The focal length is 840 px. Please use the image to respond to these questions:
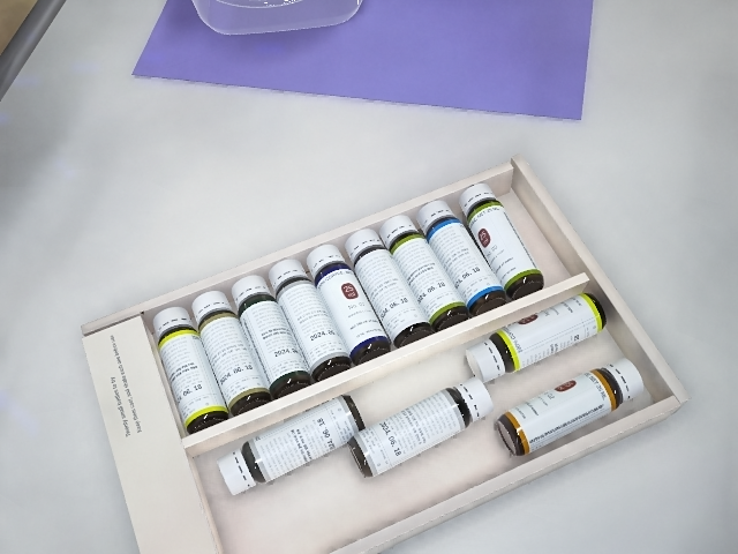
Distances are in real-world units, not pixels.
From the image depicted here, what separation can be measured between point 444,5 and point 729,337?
0.32 m

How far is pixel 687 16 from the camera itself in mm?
613

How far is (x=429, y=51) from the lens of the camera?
24.15 inches

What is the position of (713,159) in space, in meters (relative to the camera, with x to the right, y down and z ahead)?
(0.222, -0.076, 0.543)

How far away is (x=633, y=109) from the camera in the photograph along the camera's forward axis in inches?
22.49

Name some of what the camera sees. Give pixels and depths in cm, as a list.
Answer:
- small white bottle [532,435]: 43.1 cm

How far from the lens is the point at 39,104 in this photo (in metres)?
0.62

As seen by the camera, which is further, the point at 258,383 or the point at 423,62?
the point at 423,62

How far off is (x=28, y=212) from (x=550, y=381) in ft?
1.19

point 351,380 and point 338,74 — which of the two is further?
point 338,74

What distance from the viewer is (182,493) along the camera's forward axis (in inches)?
16.84

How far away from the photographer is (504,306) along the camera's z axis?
47.1cm

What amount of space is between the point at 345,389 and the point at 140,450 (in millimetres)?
114

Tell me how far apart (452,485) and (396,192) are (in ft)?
0.65

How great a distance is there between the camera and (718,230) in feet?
1.69

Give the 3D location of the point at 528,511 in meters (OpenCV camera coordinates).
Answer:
(0.083, 0.121, 0.435)

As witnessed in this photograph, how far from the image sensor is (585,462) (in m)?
0.45

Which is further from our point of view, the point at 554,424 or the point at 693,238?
the point at 693,238
